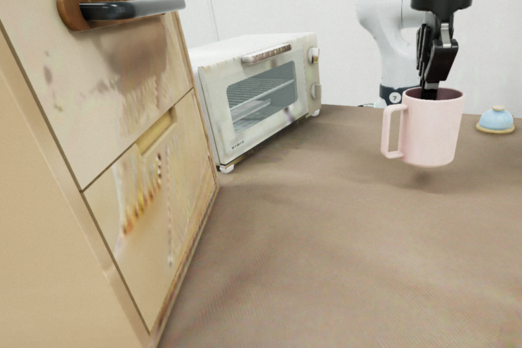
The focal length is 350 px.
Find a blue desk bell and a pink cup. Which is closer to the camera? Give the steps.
Blue desk bell: at (492, 121), depth ≈ 66.7 cm
Pink cup: at (433, 138), depth ≈ 46.7 cm
Comparison: 46.7 < 66.7
Closer: pink cup
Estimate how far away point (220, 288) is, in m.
0.390
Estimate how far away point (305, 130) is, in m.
0.794
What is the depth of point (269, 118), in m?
0.716
